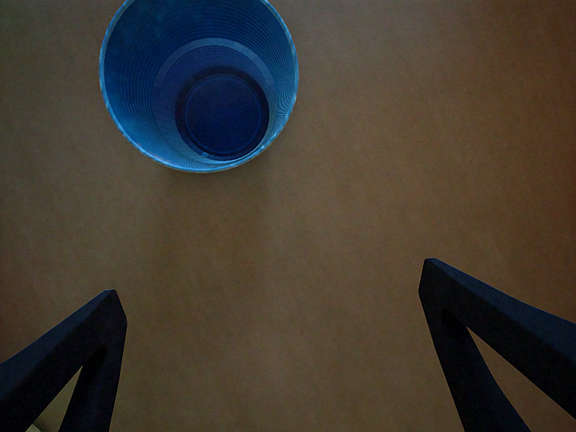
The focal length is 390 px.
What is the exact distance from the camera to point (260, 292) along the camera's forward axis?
0.785ft

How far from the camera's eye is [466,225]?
244 mm

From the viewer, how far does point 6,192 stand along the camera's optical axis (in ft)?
0.748

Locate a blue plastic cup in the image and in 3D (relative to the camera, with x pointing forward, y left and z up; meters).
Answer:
[211,69], at (0.194, 0.038, 0.072)

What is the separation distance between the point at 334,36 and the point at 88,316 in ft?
0.672

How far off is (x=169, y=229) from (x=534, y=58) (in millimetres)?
245

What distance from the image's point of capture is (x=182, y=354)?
0.783ft

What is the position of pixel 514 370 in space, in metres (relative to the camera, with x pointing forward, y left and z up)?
(0.251, -0.145, -0.099)

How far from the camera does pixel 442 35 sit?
23.7 cm

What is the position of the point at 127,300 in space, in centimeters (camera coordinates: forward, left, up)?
(23.5, 9.6, -5.0)

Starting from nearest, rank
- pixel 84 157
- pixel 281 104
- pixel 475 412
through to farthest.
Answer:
pixel 475 412 → pixel 281 104 → pixel 84 157

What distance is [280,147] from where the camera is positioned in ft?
0.772

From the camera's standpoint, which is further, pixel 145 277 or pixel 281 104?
pixel 145 277

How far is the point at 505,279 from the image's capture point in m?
0.247

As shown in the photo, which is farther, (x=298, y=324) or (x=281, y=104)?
(x=298, y=324)

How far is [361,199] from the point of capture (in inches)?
9.44

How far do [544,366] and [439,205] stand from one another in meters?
0.184

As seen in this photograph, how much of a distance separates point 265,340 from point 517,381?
164mm
